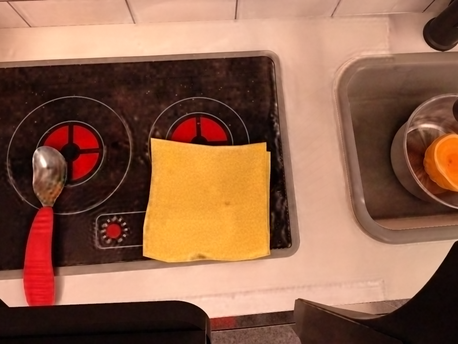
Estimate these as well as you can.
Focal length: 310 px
How much distance separates the camera from the spoon at (35, 284)? I need it in inches. Number only. 9.6
width of the yellow cloth at (209, 220)? I need it in inches. Number only. 4.1
How far apart are the yellow cloth at (209, 220) and the spoon at (35, 284) in real space, point to point? I need it in inches. Number only. 5.7
